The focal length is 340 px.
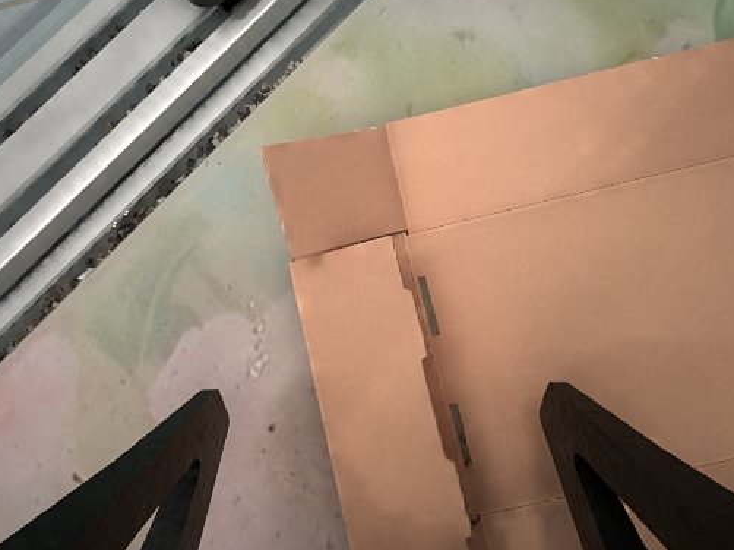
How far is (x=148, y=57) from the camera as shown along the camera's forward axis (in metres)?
0.13

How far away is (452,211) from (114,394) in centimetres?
14.3

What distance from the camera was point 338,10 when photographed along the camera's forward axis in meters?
0.15

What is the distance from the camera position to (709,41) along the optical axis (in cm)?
12.6

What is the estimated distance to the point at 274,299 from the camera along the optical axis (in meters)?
0.13

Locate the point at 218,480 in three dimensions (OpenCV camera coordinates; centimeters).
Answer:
(-5.3, 7.3, 12.9)

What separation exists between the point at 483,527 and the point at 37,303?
0.20m

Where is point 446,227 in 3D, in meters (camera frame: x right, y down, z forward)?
(0.030, -0.018, 0.123)

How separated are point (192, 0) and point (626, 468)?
0.20 m

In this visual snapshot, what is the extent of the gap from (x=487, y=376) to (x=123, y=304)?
0.455 feet

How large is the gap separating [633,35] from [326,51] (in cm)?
12.3

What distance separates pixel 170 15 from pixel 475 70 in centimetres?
13.0

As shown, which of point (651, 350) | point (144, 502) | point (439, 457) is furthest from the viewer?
point (651, 350)

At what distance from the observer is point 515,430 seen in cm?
12.3

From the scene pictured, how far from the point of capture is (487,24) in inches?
5.07

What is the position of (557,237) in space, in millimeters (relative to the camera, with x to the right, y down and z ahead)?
(70, -14, 122)

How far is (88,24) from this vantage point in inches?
5.32

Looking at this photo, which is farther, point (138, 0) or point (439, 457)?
point (138, 0)

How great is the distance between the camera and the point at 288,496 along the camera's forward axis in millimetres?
128

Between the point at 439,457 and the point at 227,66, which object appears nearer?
the point at 439,457

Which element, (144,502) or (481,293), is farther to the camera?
(481,293)

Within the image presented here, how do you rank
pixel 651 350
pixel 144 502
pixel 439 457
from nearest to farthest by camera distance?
pixel 144 502 < pixel 439 457 < pixel 651 350

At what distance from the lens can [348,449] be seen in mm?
110
